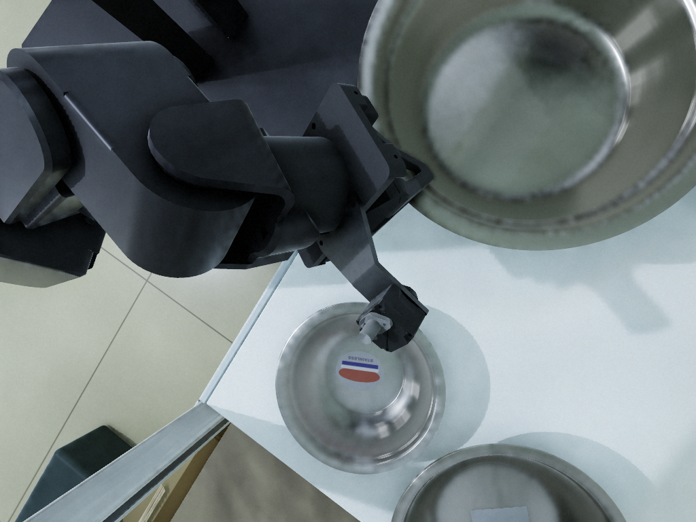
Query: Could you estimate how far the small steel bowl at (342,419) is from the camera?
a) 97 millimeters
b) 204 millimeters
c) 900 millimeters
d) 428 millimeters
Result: d
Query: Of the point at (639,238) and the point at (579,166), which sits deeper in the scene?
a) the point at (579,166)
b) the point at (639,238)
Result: b
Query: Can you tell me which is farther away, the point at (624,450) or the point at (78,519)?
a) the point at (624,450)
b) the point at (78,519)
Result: a
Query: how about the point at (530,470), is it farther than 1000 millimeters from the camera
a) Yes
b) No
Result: b
